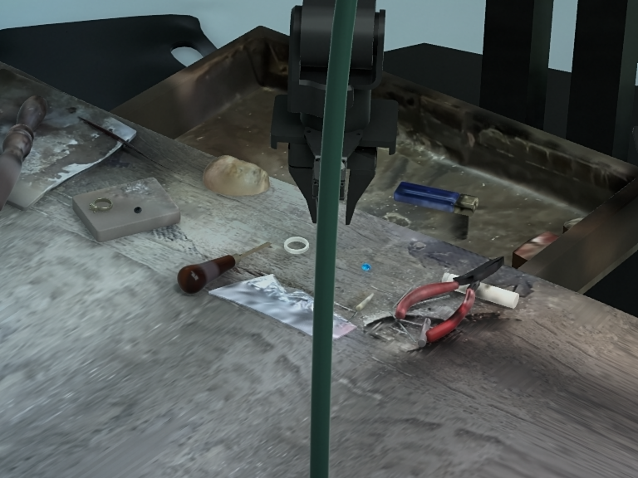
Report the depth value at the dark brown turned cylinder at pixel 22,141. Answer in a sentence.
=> The camera is 2.16 m from the dark brown turned cylinder at pixel 22,141.
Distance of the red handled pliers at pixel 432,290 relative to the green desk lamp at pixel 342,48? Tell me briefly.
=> About 0.69 m apart.
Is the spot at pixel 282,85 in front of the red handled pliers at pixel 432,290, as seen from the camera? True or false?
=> False.
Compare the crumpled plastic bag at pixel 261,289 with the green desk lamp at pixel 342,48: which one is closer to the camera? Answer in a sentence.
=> The green desk lamp is in front.
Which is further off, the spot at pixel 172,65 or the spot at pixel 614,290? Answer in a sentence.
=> That would be the spot at pixel 172,65.
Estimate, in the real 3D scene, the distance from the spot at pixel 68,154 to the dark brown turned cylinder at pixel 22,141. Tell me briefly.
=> Close to 0.05 m.
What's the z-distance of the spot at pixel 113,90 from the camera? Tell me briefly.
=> 3.26 m.
